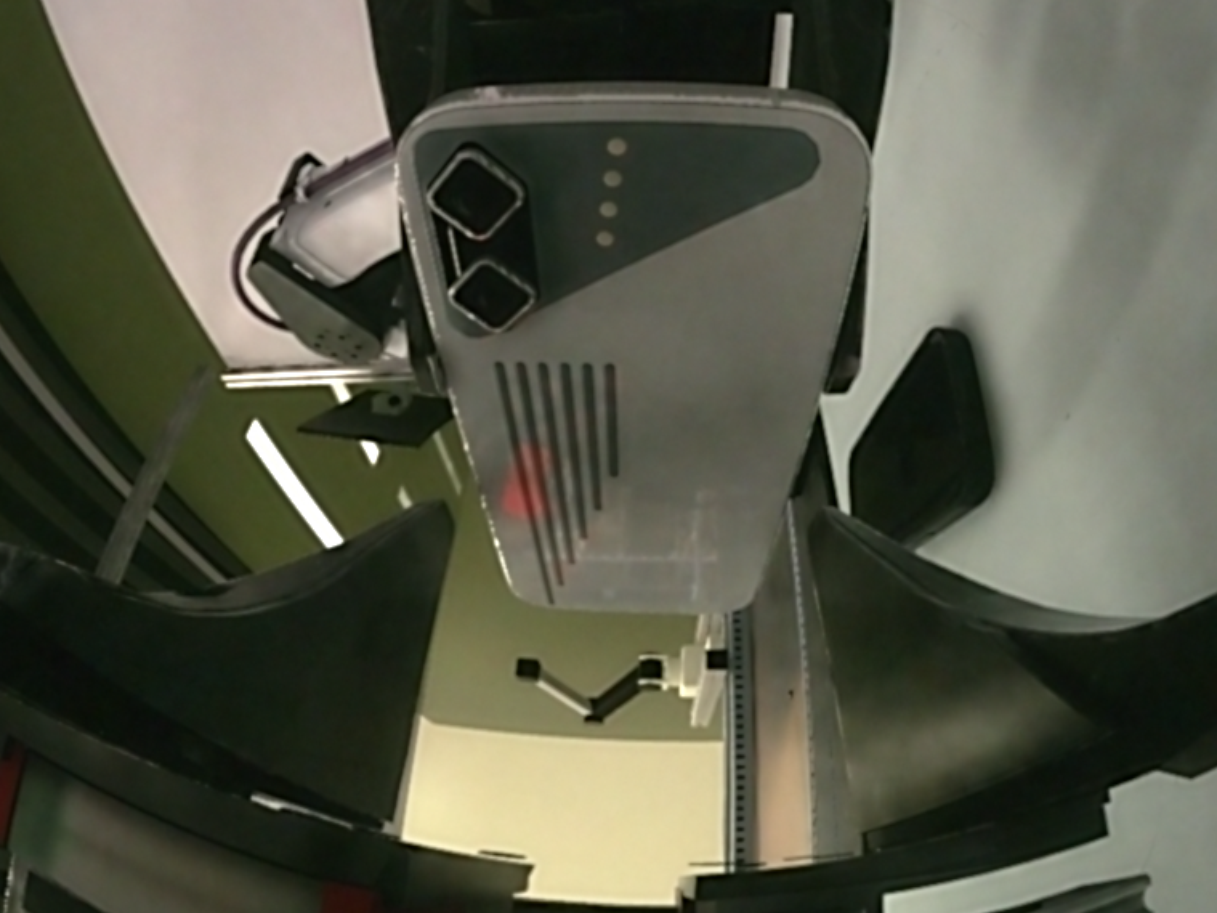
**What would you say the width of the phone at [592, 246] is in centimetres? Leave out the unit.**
7.0

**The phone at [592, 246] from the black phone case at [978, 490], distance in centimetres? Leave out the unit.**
17.8

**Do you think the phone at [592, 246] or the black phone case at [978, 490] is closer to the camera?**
phone

